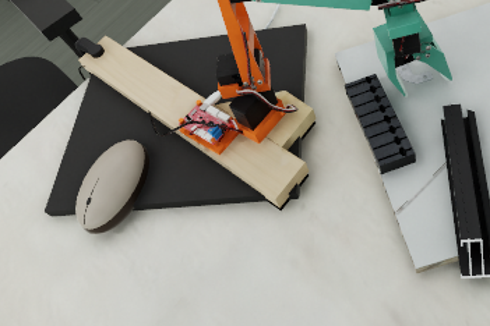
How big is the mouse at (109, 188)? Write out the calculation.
True size ≈ 11.2 cm
Edge pixels: (90, 233), (132, 140)
Size in the image = √((132 - 90)² + (233 - 140)²) = 102 px
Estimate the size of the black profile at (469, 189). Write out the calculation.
True size ≈ 17.3 cm
Edge pixels: (459, 103), (481, 277)
Size in the image = √((481 - 459)² + (277 - 103)²) = 175 px
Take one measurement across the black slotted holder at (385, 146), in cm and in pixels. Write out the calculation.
True size ≈ 3.8 cm
Edge pixels: (362, 130), (396, 116)
Size in the image = √((396 - 362)² + (130 - 116)²) = 37 px
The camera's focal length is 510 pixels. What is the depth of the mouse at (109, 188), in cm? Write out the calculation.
Distance from the camera = focal length · true size / size in the image = 510 · 11.2 / 102 = 56.0 cm
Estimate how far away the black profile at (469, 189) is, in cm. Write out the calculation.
Distance from the camera = focal length · true size / size in the image = 510 · 17.3 / 175 = 50.4 cm
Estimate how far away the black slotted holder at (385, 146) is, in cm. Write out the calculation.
Distance from the camera = focal length · true size / size in the image = 510 · 3.8 / 37 = 52.4 cm
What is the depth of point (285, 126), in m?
0.56
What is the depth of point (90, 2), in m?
2.10
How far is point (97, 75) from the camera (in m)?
0.69
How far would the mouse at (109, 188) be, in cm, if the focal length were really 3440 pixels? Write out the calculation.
Distance from the camera = focal length · true size / size in the image = 3440 · 11.2 / 102 = 377.7 cm
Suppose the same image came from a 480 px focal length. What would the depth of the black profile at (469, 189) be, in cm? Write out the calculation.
Distance from the camera = focal length · true size / size in the image = 480 · 17.3 / 175 = 47.5 cm
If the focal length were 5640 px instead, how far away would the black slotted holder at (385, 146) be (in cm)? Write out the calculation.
Distance from the camera = focal length · true size / size in the image = 5640 · 3.8 / 37 = 579.2 cm
